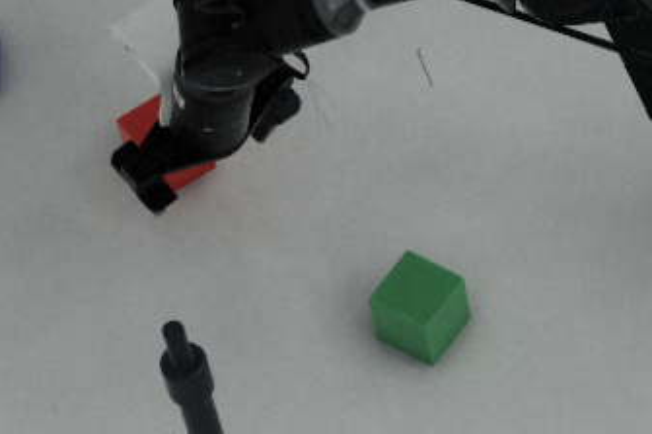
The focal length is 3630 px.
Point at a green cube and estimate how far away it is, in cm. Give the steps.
Pixel: (405, 298)
Edges: (398, 350), (440, 267)
Span in the image = √((440 - 398)² + (350 - 267)²) = 93 px
True span ≈ 7.0 cm
Depth = focal length · true span / span in the image = 3630 · 7.0 / 93 = 273.2 cm
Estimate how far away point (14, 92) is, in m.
2.82
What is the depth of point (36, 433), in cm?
261.0
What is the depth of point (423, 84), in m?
2.76
